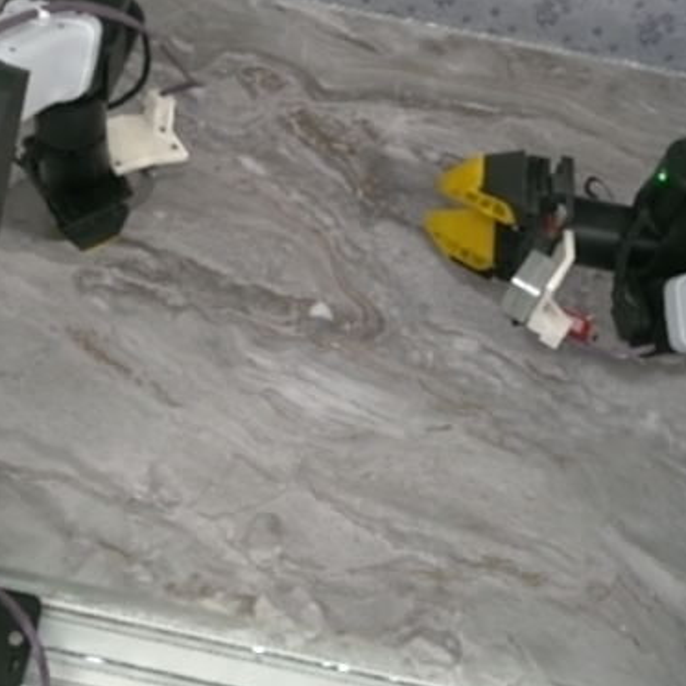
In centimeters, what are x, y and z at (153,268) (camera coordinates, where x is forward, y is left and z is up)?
(104.2, 17.2, 6.7)

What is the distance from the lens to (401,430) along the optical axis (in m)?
1.004

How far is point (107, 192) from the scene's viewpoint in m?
0.907

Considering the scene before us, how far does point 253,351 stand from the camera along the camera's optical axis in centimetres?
101.7

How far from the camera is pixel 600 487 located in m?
1.014

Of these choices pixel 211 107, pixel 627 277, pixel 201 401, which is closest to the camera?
pixel 627 277

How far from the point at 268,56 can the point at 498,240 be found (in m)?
0.389

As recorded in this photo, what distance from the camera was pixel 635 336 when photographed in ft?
2.979

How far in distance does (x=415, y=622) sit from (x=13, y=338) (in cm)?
40.1

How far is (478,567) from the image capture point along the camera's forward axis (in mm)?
953

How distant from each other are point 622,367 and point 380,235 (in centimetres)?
24.7

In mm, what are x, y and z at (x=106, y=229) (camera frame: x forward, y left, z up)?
(946, 197, 94)

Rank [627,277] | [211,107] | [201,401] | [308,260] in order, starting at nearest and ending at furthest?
[627,277] → [201,401] → [308,260] → [211,107]

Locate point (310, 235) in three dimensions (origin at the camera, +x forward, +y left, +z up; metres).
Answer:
(1.098, 0.031, 0.102)

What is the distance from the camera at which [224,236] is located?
3.532ft

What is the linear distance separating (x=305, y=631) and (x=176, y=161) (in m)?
0.382

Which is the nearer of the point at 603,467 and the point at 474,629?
the point at 474,629

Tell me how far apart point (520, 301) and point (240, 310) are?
26.6cm

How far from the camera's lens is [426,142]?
1.190 metres

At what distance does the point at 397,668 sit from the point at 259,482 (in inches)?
6.89

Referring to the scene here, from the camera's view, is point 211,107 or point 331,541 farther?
point 211,107

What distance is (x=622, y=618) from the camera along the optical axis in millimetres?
955
